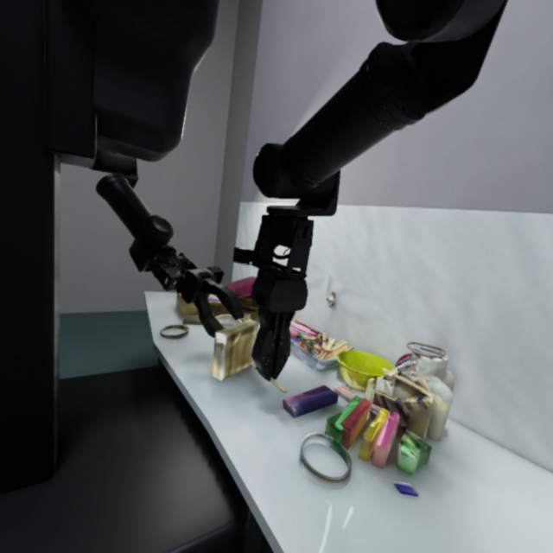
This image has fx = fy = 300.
What is the distance between the camera and the white translucent container at (437,384)? Estimated at 56 cm.
Depth estimate for the grey tape roll at (327,480), please. Around 42 cm.
Estimate depth: the spot at pixel (273,341). Depth: 52 cm.
